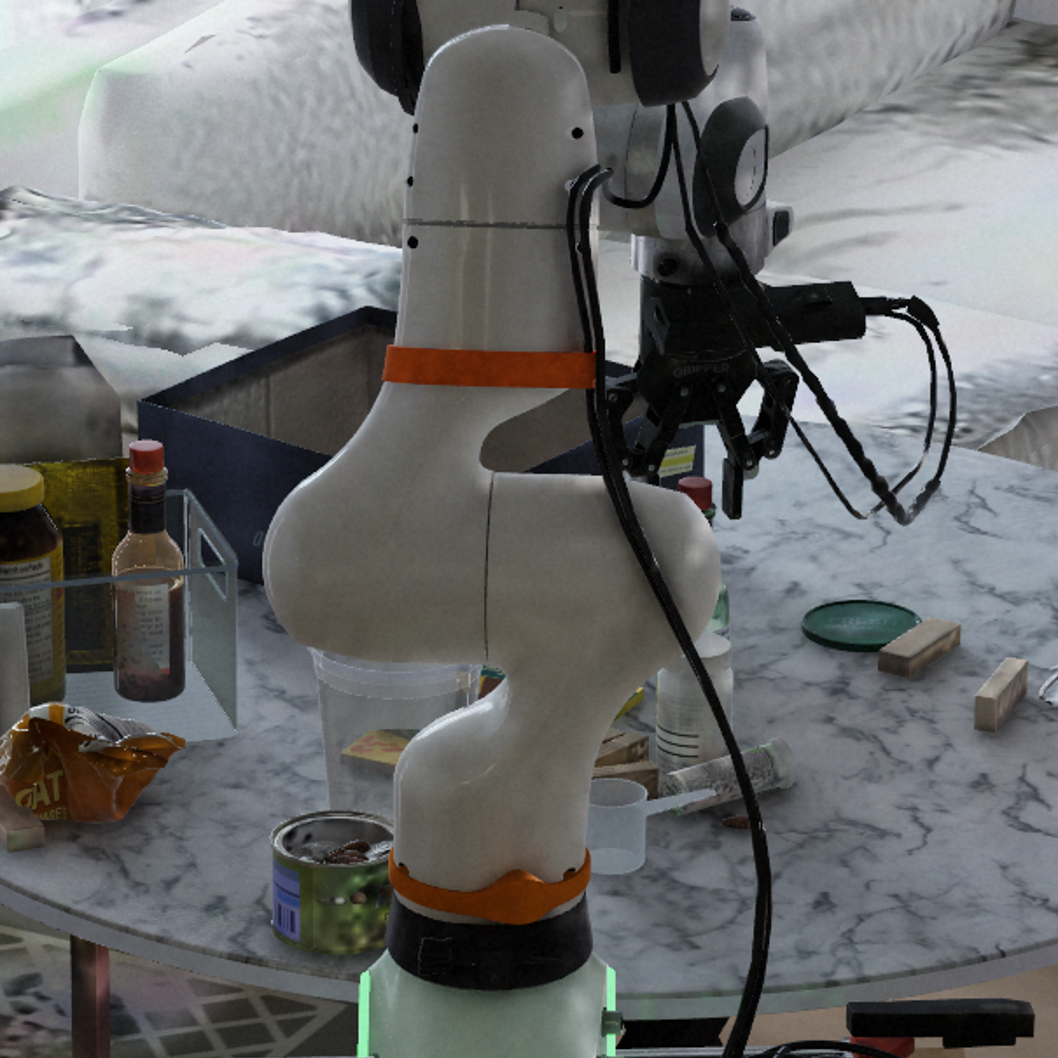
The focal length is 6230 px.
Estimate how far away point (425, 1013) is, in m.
3.529
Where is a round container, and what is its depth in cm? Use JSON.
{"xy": [298, 889], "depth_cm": 384.6}
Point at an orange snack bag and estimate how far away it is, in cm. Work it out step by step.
Pixel: (62, 740)
Endpoints: (69, 820), (96, 713)
Size in pixels = sqrt((96 - 69)^2 + (820 - 713)^2) = 110 px
Actual size ≈ 7.1 cm
Depth = focal length * actual size / size in pixels = 6230 * 7.1 / 110 = 402.1 cm
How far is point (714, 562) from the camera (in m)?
3.497
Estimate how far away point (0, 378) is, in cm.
418.0
